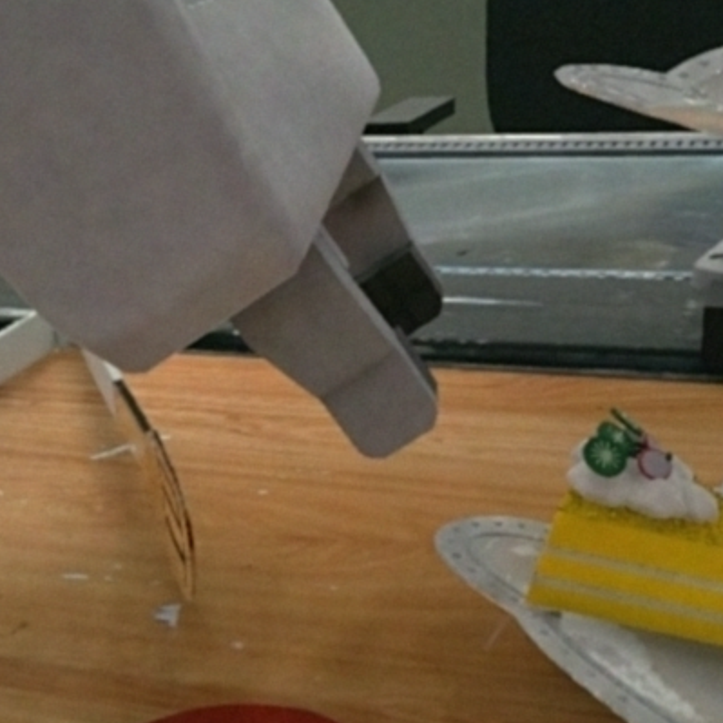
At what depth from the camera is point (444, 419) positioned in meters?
0.497

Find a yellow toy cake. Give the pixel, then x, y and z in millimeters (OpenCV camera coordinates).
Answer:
[624,510], at (62, 35, 299)

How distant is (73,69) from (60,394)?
0.393 meters

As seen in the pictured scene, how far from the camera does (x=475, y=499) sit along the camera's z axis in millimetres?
424

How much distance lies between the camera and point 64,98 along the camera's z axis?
172 millimetres

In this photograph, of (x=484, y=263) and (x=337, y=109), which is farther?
(x=484, y=263)

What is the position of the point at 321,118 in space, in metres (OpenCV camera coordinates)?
(-0.008, -0.045, 0.243)

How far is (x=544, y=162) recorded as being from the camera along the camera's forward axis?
3.335 feet

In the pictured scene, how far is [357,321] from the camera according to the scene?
9.02 inches

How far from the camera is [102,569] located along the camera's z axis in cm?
38.7

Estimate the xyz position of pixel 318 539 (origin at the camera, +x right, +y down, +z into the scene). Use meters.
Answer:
(-0.014, 0.057, 0.400)

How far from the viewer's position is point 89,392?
21.65 inches

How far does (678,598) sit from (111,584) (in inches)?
6.69

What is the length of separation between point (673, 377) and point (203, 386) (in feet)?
0.670

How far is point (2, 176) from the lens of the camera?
0.577ft

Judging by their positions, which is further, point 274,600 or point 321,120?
point 274,600

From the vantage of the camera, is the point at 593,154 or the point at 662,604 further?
the point at 593,154

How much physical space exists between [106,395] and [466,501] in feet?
0.542
